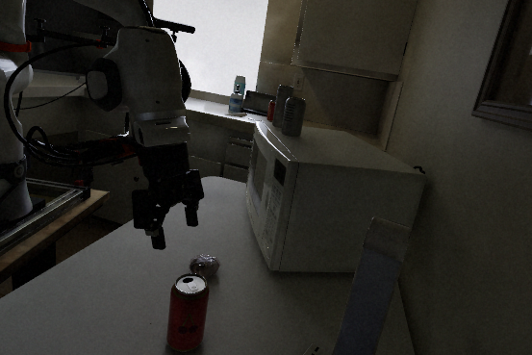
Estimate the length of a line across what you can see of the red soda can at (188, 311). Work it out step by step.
Actual size ≈ 6.4 cm
Edges: (169, 310), (206, 313)
Size in pixels = √((206 − 169)² + (313 − 310)²) = 37 px
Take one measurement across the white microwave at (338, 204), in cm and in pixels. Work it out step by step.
Actual size ≈ 54.1 cm
Edges: (245, 192), (416, 214)
Size in pixels = √((416 − 245)² + (214 − 192)²) = 172 px
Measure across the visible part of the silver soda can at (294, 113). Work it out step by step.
Actual size ≈ 12.4 cm
Edges: (290, 136), (297, 97)
Size in pixels = √((297 − 290)² + (136 − 97)²) = 40 px
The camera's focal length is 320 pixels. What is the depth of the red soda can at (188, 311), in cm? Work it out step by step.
Distance = focal length × actual size / size in pixels = 320 × 6.4 / 37 = 55.4 cm
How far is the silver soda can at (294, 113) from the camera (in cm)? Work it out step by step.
Distance = focal length × actual size / size in pixels = 320 × 12.4 / 40 = 99.2 cm
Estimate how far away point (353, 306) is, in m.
0.290
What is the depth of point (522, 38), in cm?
50.8
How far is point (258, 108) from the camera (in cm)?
210.6
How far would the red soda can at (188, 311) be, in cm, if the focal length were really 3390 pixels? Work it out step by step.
Distance = focal length × actual size / size in pixels = 3390 × 6.4 / 37 = 586.4 cm
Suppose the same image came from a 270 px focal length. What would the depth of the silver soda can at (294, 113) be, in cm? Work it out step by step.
Distance = focal length × actual size / size in pixels = 270 × 12.4 / 40 = 83.7 cm
